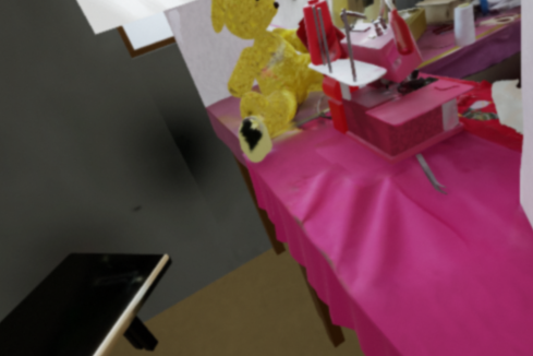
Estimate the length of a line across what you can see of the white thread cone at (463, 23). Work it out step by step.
Physical size ≈ 11.4 cm
Edge pixels: (463, 3), (465, 45)
Size in the image = √((465 - 463)² + (45 - 3)²) = 42 px
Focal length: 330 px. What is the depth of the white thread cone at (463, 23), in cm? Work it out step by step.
Distance = focal length · physical size / size in the image = 330 · 11.4 / 42 = 89.6 cm
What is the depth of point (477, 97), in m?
0.668
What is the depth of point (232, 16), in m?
0.788
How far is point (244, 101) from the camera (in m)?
0.722
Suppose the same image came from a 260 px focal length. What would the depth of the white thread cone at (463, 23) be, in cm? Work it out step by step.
Distance = focal length · physical size / size in the image = 260 · 11.4 / 42 = 70.6 cm
